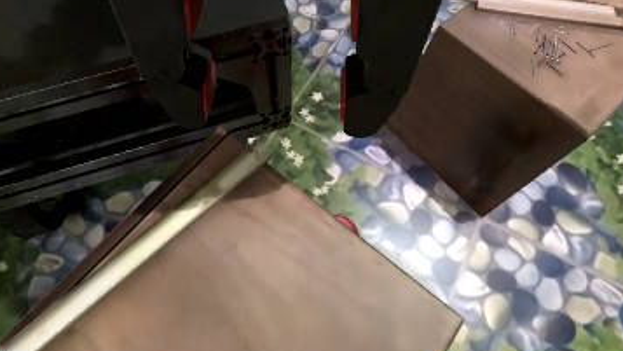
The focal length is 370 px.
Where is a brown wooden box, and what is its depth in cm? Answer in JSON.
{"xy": [465, 124], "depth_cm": 56.8}
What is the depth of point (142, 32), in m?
0.200
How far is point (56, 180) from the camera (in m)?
0.425
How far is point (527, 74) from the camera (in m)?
0.472
